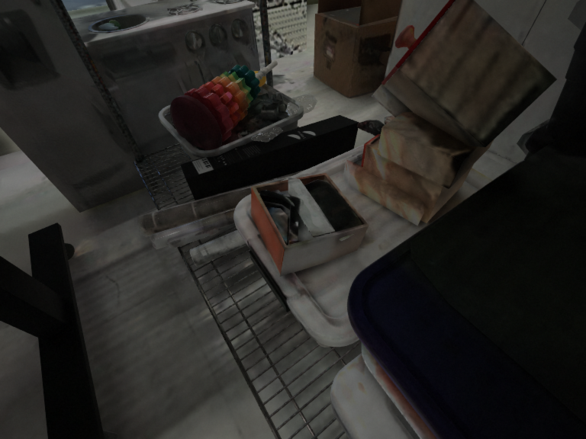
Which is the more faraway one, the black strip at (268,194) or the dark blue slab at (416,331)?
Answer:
That would be the black strip.
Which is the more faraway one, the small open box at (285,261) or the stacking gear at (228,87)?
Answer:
That would be the stacking gear.
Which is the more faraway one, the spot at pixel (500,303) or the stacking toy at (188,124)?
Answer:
That would be the stacking toy at (188,124).
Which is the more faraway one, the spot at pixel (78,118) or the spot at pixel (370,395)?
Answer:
That would be the spot at pixel (78,118).
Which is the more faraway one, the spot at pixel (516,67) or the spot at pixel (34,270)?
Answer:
That would be the spot at pixel (34,270).
